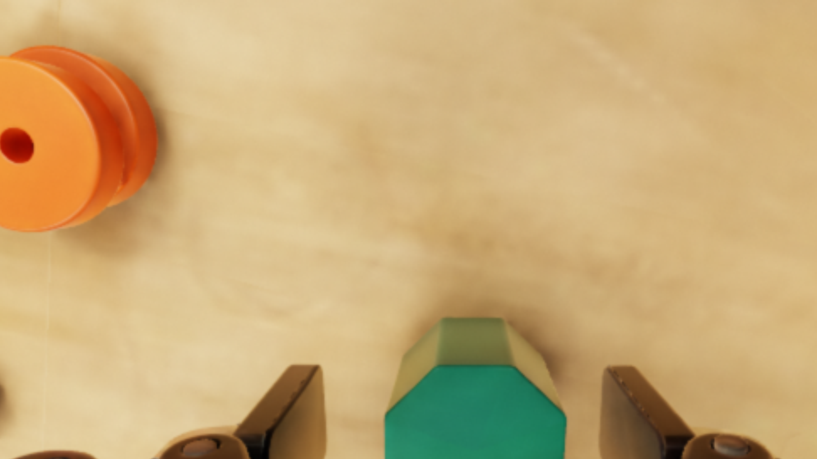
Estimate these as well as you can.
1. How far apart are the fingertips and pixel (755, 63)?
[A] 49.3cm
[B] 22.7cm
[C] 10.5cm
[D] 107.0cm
C
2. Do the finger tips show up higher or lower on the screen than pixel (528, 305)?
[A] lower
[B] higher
A
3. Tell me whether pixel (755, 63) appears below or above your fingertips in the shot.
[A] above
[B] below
A
